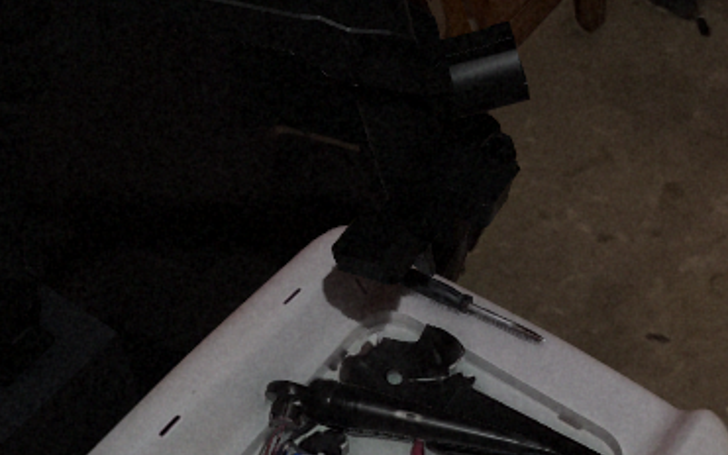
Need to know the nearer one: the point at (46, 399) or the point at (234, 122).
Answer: point at (46, 399)
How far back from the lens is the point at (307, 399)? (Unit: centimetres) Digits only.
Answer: 106.8
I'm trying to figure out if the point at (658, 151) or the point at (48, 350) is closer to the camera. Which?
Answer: point at (48, 350)
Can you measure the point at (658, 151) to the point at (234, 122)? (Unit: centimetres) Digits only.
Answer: 63.9
